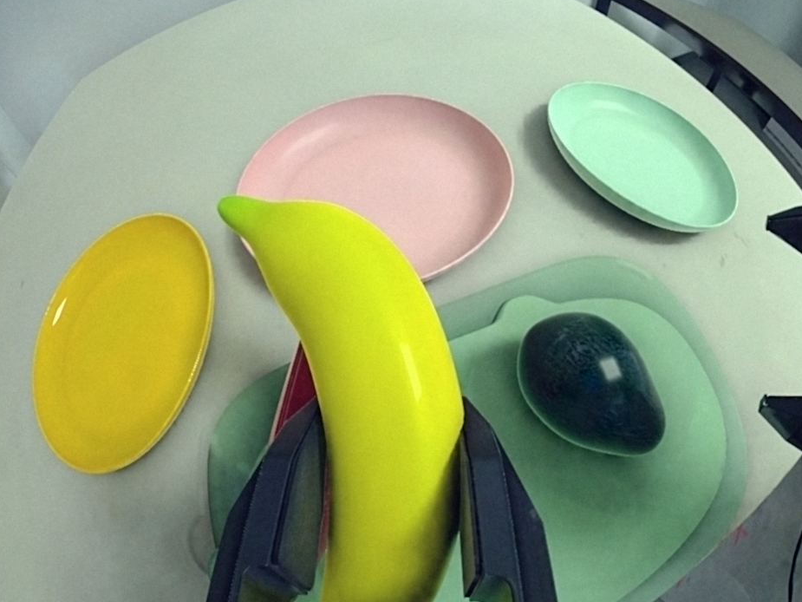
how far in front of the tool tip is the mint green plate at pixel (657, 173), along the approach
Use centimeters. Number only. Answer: 22
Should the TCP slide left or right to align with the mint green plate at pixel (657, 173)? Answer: right
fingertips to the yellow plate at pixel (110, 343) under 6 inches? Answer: Nope.
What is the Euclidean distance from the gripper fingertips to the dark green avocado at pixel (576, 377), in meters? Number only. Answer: 0.08
